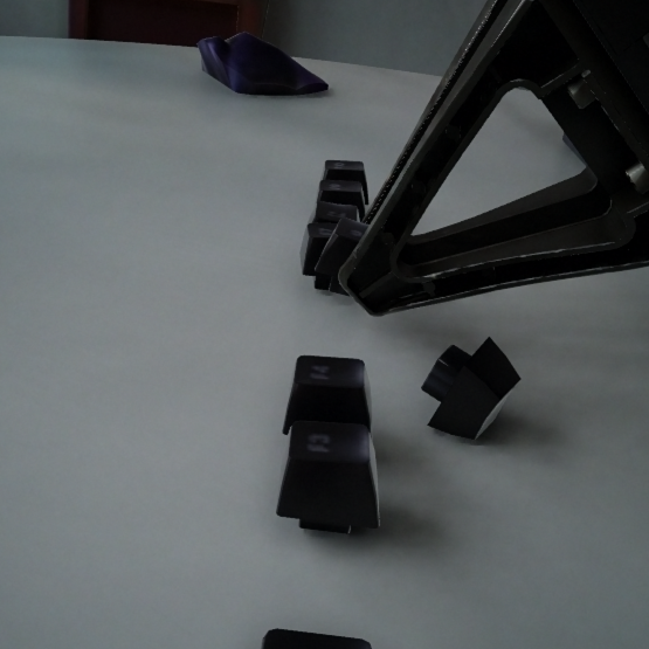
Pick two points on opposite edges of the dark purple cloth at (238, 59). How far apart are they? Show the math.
Actual size ≈ 6.5 cm
Edge pixels: (199, 40), (306, 94)
Size in pixels = √((306 − 199)² + (94 − 40)²) = 120 px
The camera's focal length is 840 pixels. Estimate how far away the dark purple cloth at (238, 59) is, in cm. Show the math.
Depth = focal length × actual size / size in pixels = 840 × 6.5 / 120 = 45.5 cm
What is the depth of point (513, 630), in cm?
13.1
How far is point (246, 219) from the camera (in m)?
0.281
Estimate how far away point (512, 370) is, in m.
0.177
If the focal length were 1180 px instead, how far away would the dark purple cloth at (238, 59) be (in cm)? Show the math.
Depth = focal length × actual size / size in pixels = 1180 × 6.5 / 120 = 63.9 cm
